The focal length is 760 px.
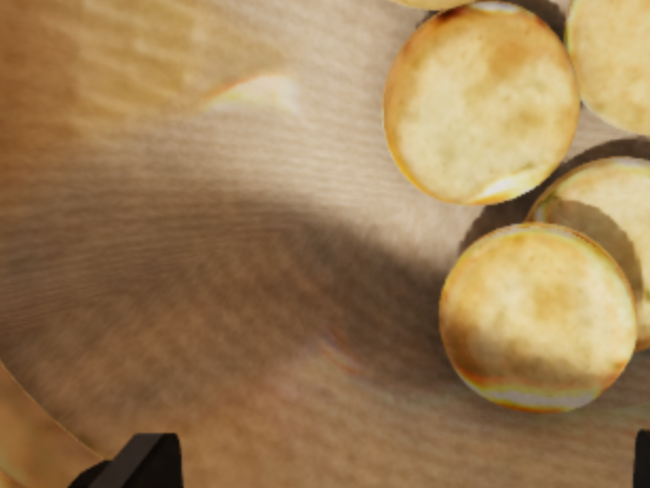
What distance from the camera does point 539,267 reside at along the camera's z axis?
1.095ft

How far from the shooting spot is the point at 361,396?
1.186ft

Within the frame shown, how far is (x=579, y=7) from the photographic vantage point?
33.9 cm

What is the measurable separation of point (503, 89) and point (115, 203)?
17.2 centimetres

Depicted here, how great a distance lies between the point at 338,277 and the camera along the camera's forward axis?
0.38 meters

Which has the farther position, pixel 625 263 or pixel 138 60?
pixel 625 263

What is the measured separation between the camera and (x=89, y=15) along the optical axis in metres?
0.28

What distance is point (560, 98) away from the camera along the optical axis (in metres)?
0.34

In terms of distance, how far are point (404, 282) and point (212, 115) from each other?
4.95 inches

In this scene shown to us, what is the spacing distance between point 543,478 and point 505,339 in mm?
68

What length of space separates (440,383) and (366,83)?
0.15 metres

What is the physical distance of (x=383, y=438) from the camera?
13.65 inches

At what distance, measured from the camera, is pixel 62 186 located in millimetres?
276

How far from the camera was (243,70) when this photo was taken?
33.6cm

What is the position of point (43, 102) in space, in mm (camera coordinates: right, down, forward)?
(-90, -45, 265)

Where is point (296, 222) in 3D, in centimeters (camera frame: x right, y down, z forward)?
(-1.2, -1.0, 37.0)

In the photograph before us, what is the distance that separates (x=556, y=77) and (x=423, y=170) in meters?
0.07

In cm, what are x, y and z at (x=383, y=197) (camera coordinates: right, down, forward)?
(3.0, -2.2, 37.5)

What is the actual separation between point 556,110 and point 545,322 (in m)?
0.10
